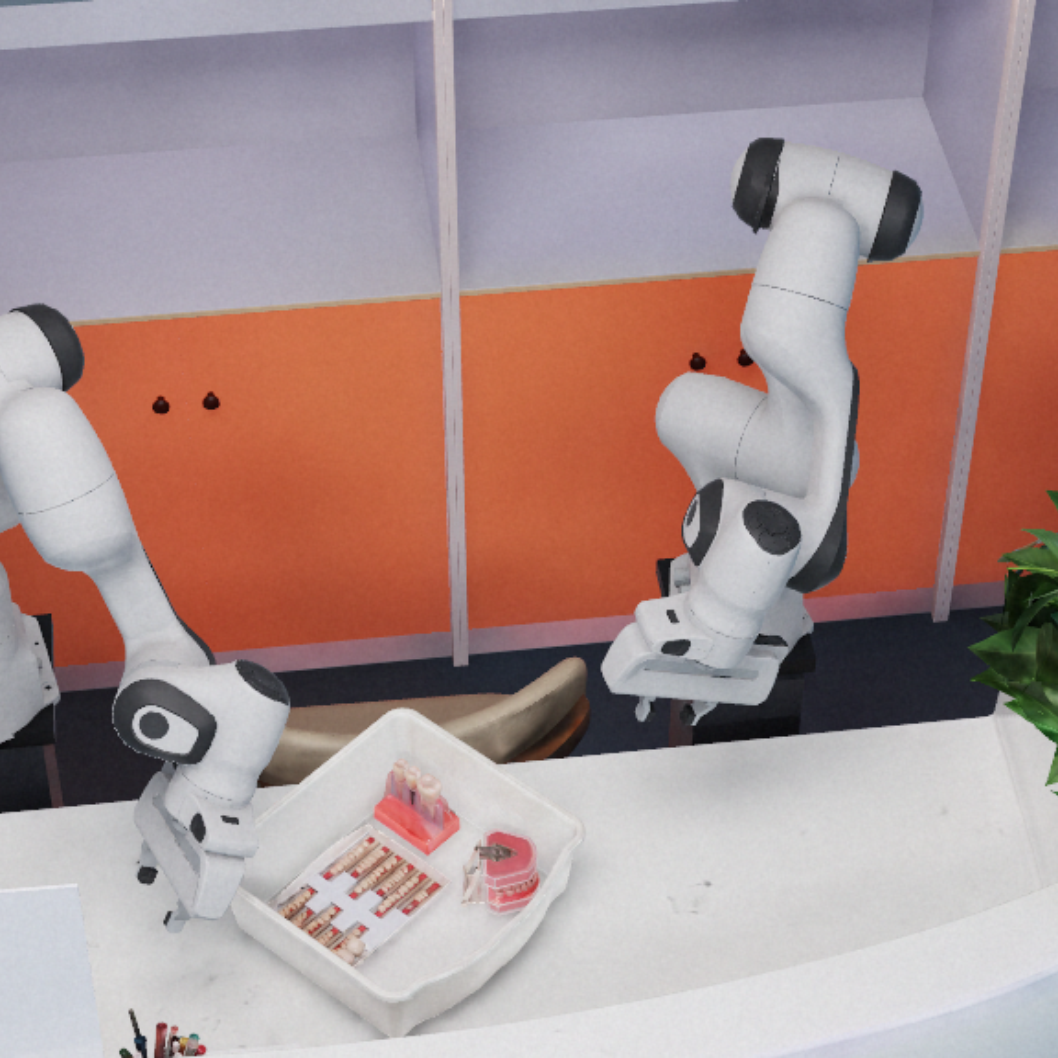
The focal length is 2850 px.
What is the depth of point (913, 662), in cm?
465.1
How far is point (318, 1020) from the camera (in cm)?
319.0
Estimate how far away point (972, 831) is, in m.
3.42
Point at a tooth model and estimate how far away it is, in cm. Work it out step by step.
Position in the image: (421, 825)
Endpoints: (386, 784), (455, 833)
Apparent size = sqrt((455 - 386)^2 + (833 - 784)^2) = 85 px
Real size ≈ 10.0 cm
Depth = focal length * real size / apparent size = 2850 * 10.0 / 85 = 335.3 cm
